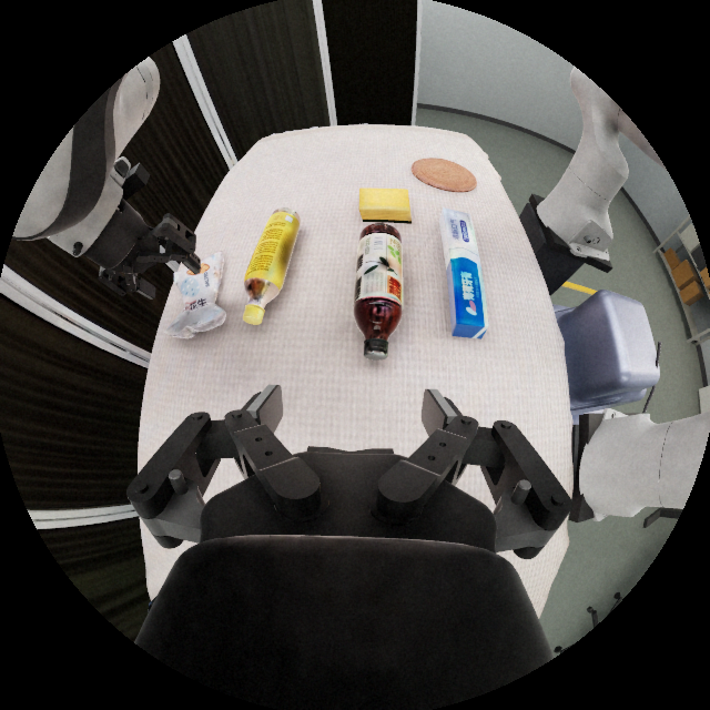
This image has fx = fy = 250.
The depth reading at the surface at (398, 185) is 43.2 cm.
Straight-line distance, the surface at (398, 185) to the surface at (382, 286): 31.6 cm.
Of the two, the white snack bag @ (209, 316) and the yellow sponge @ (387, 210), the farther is the yellow sponge.
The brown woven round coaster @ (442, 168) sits 44.7 cm from the camera.
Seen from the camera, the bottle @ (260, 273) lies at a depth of 30.7 cm.
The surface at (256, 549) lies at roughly 2.2 cm from the camera.
